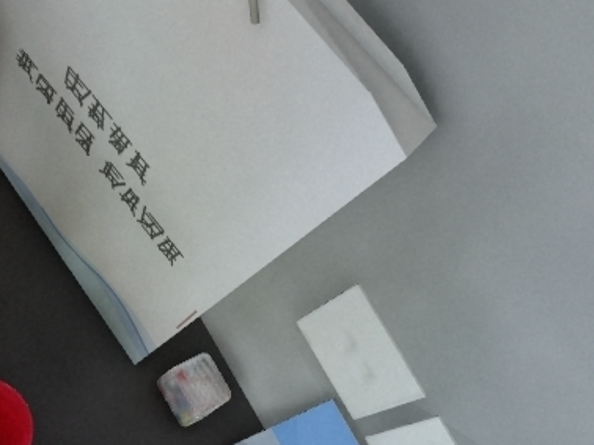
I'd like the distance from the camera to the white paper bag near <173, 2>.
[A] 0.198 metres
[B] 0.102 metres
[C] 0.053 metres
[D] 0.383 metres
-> D
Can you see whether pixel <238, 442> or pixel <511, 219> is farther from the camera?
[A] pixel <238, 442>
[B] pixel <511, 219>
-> A
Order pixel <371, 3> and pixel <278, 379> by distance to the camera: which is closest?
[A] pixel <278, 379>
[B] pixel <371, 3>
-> B
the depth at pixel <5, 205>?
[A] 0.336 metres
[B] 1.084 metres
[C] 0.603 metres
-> C
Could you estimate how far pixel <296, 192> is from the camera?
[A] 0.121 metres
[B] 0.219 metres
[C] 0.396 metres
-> C
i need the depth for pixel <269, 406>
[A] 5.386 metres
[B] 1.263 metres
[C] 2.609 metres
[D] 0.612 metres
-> D
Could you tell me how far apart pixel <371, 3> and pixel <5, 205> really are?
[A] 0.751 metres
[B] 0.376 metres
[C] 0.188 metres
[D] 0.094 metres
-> B
